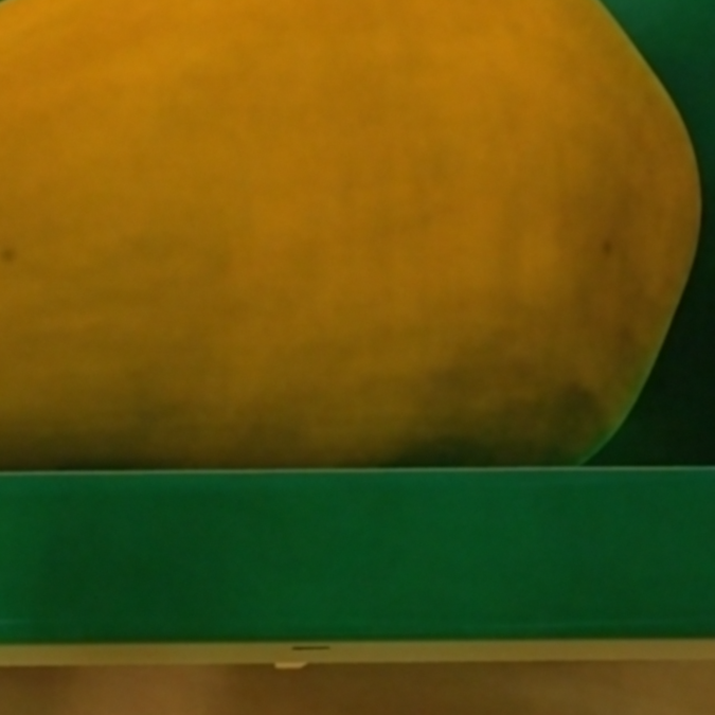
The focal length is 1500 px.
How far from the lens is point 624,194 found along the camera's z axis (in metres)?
0.114

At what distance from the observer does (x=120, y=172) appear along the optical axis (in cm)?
10.8

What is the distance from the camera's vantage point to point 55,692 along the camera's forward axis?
0.503 ft

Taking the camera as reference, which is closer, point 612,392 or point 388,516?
point 388,516

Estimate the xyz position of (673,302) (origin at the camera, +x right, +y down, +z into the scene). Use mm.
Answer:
(26, -5, 125)

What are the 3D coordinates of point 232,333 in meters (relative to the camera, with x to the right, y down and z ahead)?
(-0.009, -0.002, 0.108)

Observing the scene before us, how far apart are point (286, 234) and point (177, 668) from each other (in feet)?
0.212

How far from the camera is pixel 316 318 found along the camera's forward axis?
0.108 meters

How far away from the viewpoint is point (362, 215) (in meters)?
0.107

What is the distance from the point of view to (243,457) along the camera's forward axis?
0.114 meters

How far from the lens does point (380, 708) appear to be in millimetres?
155

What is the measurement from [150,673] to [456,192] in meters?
0.070

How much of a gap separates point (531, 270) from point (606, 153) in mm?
11

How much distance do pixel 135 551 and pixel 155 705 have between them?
0.207ft

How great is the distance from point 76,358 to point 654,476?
0.042m

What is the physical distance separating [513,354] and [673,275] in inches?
0.74

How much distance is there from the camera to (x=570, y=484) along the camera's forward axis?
0.099 m

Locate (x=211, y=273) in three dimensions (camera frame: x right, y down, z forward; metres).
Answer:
(-0.010, -0.006, 0.107)

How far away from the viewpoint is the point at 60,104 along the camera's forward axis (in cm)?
11.0

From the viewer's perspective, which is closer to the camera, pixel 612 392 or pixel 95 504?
pixel 95 504
